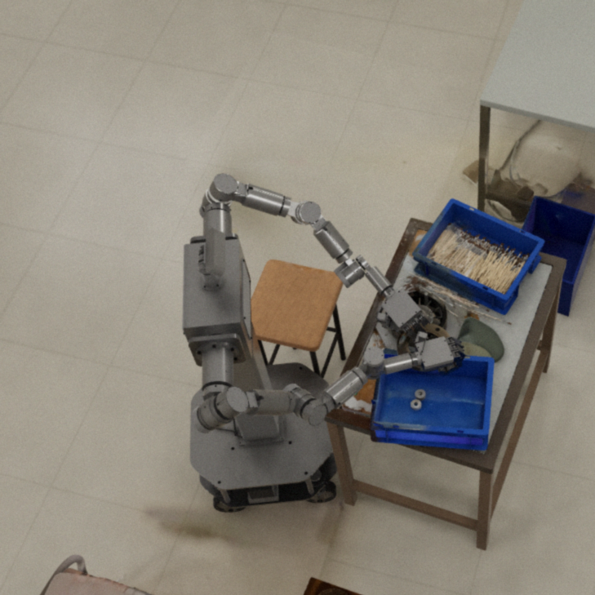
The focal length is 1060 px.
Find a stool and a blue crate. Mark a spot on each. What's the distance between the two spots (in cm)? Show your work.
Stool: pixel (290, 307), depth: about 412.6 cm
Blue crate: pixel (441, 276), depth: about 393.1 cm
Difference across the image: about 59.4 cm
Depth difference = 412.6 - 393.1 = 19.5 cm
Distance = sqrt(difference across the image^2 + depth difference^2) = sqrt(59.4^2 + 19.5^2) = 62.5 cm
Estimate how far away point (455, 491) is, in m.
4.366
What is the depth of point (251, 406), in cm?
312.1
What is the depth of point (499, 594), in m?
4.133
